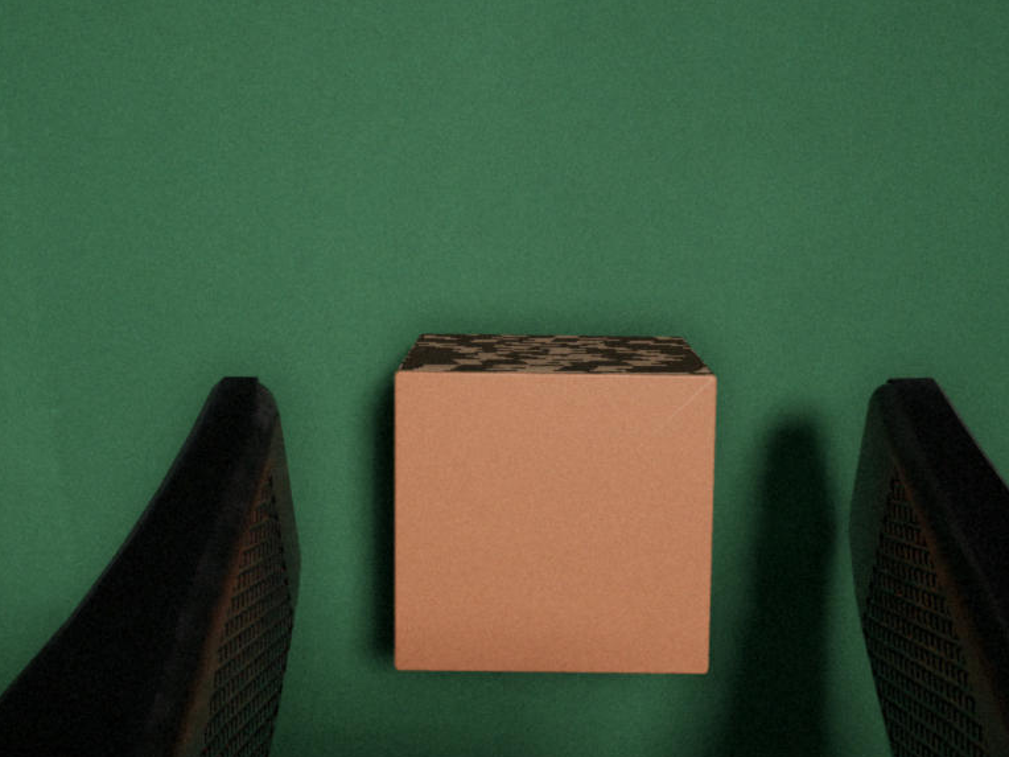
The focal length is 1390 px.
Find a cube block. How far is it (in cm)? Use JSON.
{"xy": [575, 456], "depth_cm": 13.2}
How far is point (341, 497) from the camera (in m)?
0.16
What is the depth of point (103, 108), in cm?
15.7
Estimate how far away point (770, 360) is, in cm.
16.1
